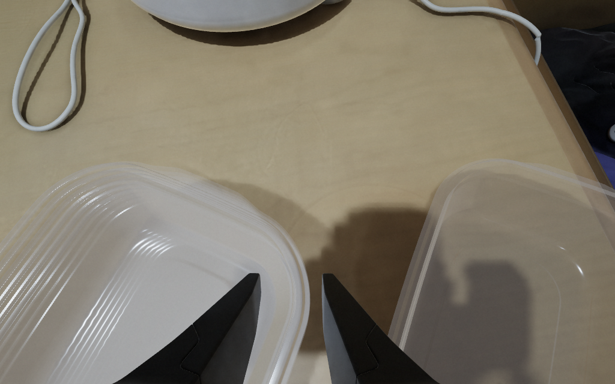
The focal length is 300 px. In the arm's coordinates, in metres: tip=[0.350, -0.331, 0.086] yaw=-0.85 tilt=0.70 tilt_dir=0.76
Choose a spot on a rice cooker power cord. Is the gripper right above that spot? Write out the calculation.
Rice cooker power cord: pixel (72, 59)
Where the gripper would land: (294, 287)
Offset right in the image ≈ -0.219 m
Offset up in the image ≈ 0.210 m
Image right, in the arm's axes = (cos(yaw), sin(yaw)) = (cos(-0.85), sin(-0.85)) = (0.660, -0.751)
Image up, in the arm's axes = (-sin(yaw), cos(yaw)) = (0.751, 0.660)
Move = offset right · image right + offset up · image up = -0.219 · (0.660, -0.751) + 0.210 · (0.751, 0.660) = (0.013, 0.303) m
Target = tip + move = (0.350, -0.331) + (0.013, 0.303) = (0.363, -0.028) m
Distance to move = √(0.013² + 0.303²) = 0.303 m
Lined up (within 0.02 m)? 0.303 ≥ 0.02, so no
